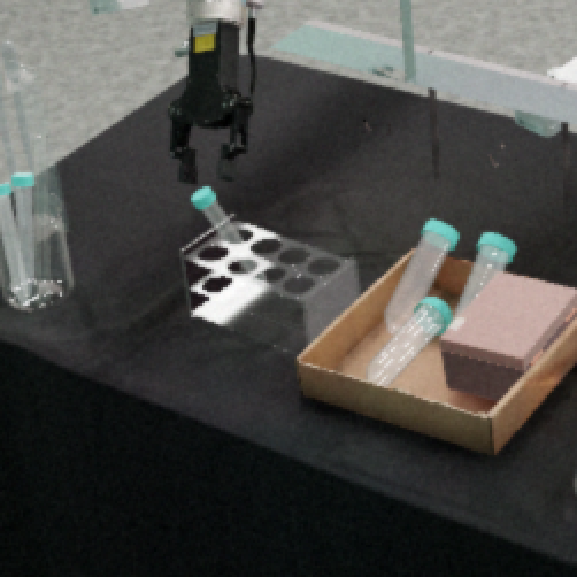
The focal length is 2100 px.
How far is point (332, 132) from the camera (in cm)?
229.7
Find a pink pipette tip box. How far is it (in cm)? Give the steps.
Location: (518, 318)
Endpoints: (450, 389), (548, 283)
Size in pixels = √((548 − 450)² + (389 − 283)²) = 144 px
Physical size ≈ 13.2 cm
Depth = focal length × physical size / size in pixels = 2100 × 13.2 / 144 = 192.5 cm
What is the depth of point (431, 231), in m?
1.961
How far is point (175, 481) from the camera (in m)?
1.911
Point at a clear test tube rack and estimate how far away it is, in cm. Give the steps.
Location: (281, 325)
Endpoints: (247, 335), (283, 236)
Size in pixels = √((283 − 247)² + (335 − 236)²) = 105 px
Physical size ≈ 9.8 cm
Depth = focal length × physical size / size in pixels = 2100 × 9.8 / 105 = 196.0 cm
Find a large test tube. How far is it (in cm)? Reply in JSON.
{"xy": [403, 350], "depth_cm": 187.4}
